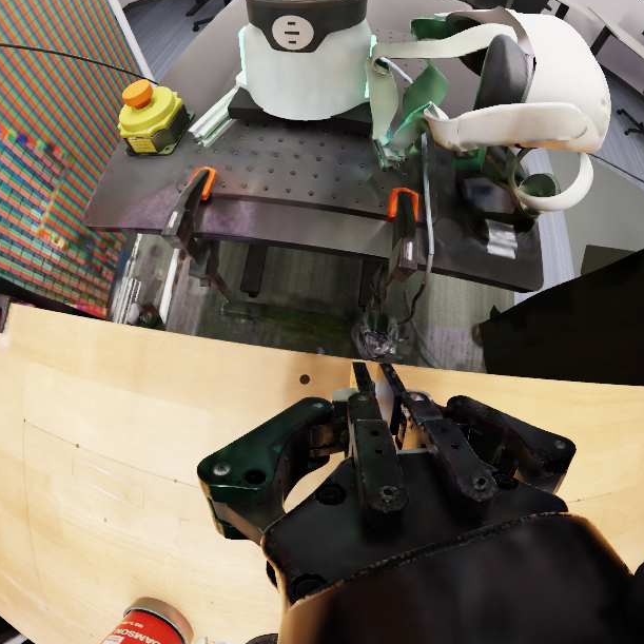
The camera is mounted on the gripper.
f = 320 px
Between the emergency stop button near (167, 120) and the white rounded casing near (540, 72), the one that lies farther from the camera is the emergency stop button.
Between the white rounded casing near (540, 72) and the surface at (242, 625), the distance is 22 in.
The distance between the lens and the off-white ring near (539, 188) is 10 in.
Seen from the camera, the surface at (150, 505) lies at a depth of 10 in.
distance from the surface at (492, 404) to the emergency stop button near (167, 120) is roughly 19 in
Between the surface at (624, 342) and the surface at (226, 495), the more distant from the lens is the surface at (624, 342).
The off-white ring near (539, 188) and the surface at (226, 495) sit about 15 in from each other.
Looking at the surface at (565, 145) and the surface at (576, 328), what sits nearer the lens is the surface at (565, 145).
